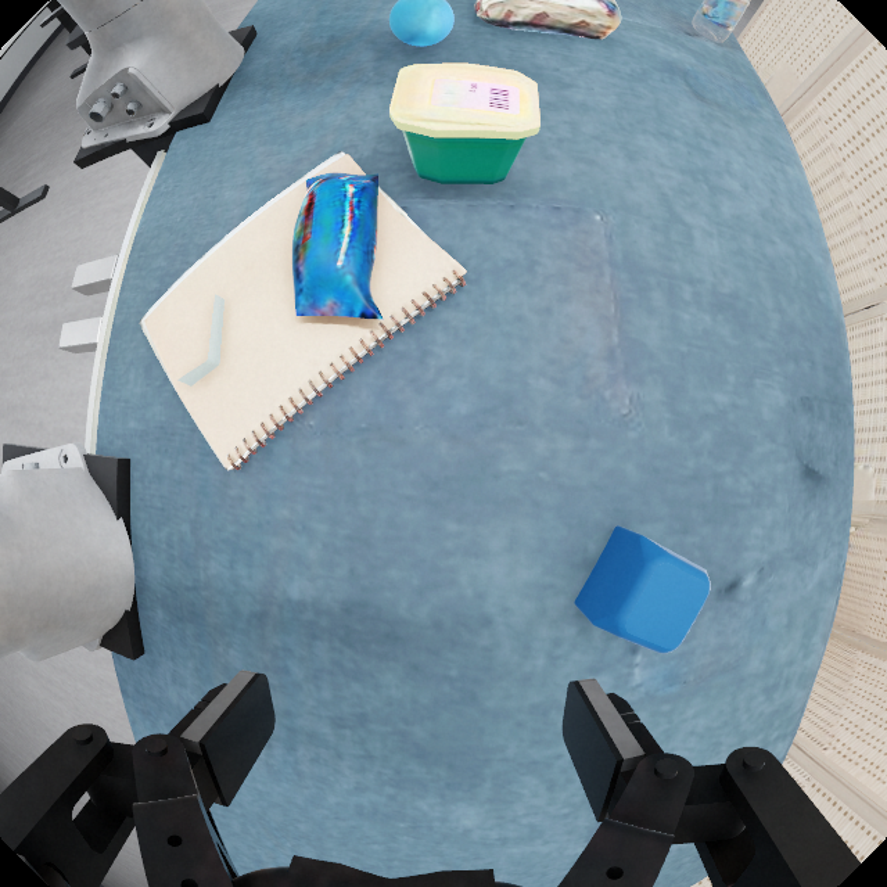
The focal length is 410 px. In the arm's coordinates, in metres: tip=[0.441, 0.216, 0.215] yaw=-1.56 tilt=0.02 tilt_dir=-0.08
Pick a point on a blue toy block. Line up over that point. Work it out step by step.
Blue toy block: pixel (614, 599)
Going straight down, the gripper lands at: (430, 565)
Offset right in the picture ≈ 0.108 m
Offset up in the picture ≈ -0.013 m
Picture right, in the arm's axes = (cos(yaw), sin(yaw)) = (cos(-1.56), sin(-1.56)) = (0.011, -1.000)
Picture up, in the arm's axes = (-sin(yaw), cos(yaw)) = (1.000, 0.011)
Move = offset right · picture right + offset up · picture up = 0.108 · (0.011, -1.000) + (-0.013) · (1.000, 0.011) = (-0.012, -0.108) m
Goal = tip + move = (0.441, 0.216) + (-0.012, -0.108) = (0.429, 0.108) m
Length of the move = √((-0.012)² + (-0.108)²) = 0.109 m
Lined up before the move (within 0.02 m)? 0.109 ≥ 0.02, so no
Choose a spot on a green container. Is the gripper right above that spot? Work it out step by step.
Green container: pixel (427, 164)
Going straight down, the gripper lands at: (430, 565)
Offset right in the picture ≈ -0.001 m
Offset up in the picture ≈ 0.276 m
Picture right, in the arm's axes = (cos(yaw), sin(yaw)) = (cos(-1.56), sin(-1.56)) = (0.011, -1.000)
Picture up, in the arm's axes = (-sin(yaw), cos(yaw)) = (1.000, 0.011)
Move = offset right · picture right + offset up · picture up = -0.001 · (0.011, -1.000) + 0.276 · (1.000, 0.011) = (0.276, 0.004) m
Goal = tip + move = (0.441, 0.216) + (0.276, 0.004) = (0.717, 0.220) m
Length of the move = √(0.276² + 0.004²) = 0.276 m
Lined up (within 0.02 m)? 0.276 ≥ 0.02, so no
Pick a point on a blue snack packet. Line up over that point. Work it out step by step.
Blue snack packet: pixel (348, 215)
Going straight down, the gripper lands at: (430, 565)
Offset right in the picture ≈ -0.051 m
Offset up in the picture ≈ 0.224 m
Picture right, in the arm's axes = (cos(yaw), sin(yaw)) = (cos(-1.56), sin(-1.56)) = (0.011, -1.000)
Picture up, in the arm's axes = (-sin(yaw), cos(yaw)) = (1.000, 0.011)
Move = offset right · picture right + offset up · picture up = -0.051 · (0.011, -1.000) + 0.224 · (1.000, 0.011) = (0.223, 0.053) m
Goal = tip + move = (0.441, 0.216) + (0.223, 0.053) = (0.664, 0.269) m
Length of the move = √(0.223² + 0.053²) = 0.229 m
Lined up before the move (within 0.02 m)? 0.229 ≥ 0.02, so no
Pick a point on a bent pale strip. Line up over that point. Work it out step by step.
Bent pale strip: pixel (216, 318)
Going straight down, the gripper lands at: (430, 565)
Offset right in the picture ≈ -0.147 m
Offset up in the picture ≈ 0.167 m
Picture right, in the arm's axes = (cos(yaw), sin(yaw)) = (cos(-1.56), sin(-1.56)) = (0.011, -1.000)
Picture up, in the arm's axes = (-sin(yaw), cos(yaw)) = (1.000, 0.011)
Move = offset right · picture right + offset up · picture up = -0.147 · (0.011, -1.000) + 0.167 · (1.000, 0.011) = (0.165, 0.149) m
Goal = tip + move = (0.441, 0.216) + (0.165, 0.149) = (0.606, 0.365) m
Length of the move = √(0.165² + 0.149²) = 0.222 m
Lined up before the move (within 0.02 m)? 0.222 ≥ 0.02, so no
